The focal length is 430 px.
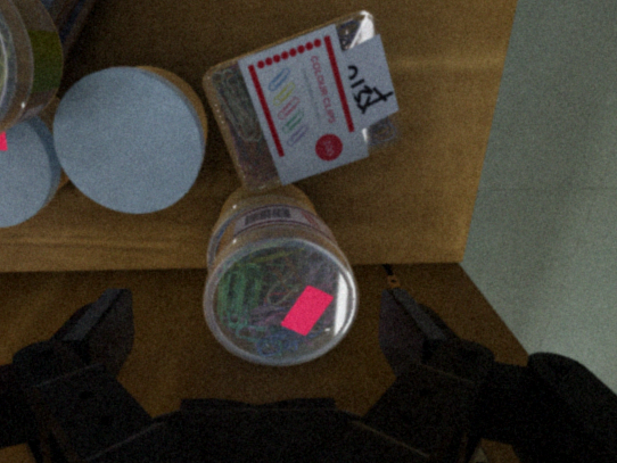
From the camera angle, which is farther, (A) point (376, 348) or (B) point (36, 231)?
(B) point (36, 231)

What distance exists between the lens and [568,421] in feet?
0.288

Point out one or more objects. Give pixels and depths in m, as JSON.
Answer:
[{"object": "clear paper clip tub", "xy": [268, 217], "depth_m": 0.169}]

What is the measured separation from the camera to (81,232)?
0.228 metres

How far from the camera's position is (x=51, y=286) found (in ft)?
0.744

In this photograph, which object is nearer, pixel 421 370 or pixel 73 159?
pixel 421 370

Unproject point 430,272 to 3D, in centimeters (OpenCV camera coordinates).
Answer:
(7.0, 2.4, 25.6)

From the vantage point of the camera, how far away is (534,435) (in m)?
0.102

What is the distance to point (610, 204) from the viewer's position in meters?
1.384

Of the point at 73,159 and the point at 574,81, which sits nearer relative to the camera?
the point at 73,159

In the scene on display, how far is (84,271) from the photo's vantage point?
9.50 inches

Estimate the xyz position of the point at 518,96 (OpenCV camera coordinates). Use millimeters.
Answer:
(557, -363, 1196)

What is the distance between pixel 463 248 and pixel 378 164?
7.6 cm

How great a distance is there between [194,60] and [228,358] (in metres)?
0.139

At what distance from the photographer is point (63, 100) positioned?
0.519 feet

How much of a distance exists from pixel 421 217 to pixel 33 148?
0.196 metres

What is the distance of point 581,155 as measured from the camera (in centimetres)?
129.7

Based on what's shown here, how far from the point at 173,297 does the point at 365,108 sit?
5.46 inches
